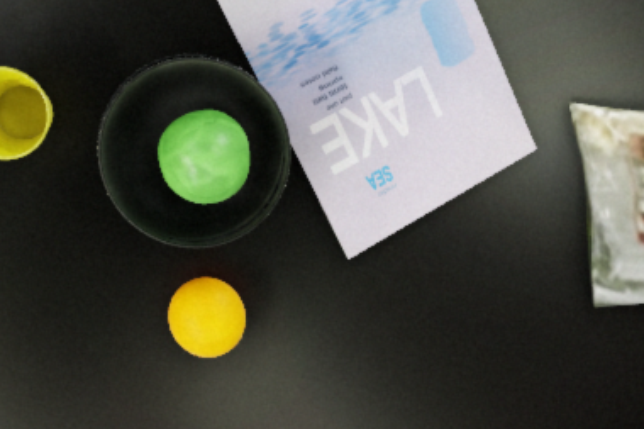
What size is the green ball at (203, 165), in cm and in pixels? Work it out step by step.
Physical span ≈ 8.0 cm
Opposite edges: (203, 110), (203, 203)
Span in the image = 203 - 110 = 93 px
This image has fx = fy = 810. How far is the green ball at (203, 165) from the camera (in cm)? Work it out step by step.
Distance = focal length · physical span / span in the image = 810 · 8.0 / 93 = 69.7 cm
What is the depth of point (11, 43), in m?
0.756
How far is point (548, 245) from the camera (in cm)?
84.5
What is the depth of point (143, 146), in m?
0.751
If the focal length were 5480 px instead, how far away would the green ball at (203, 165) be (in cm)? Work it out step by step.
Distance = focal length · physical span / span in the image = 5480 · 8.0 / 93 = 471.4 cm
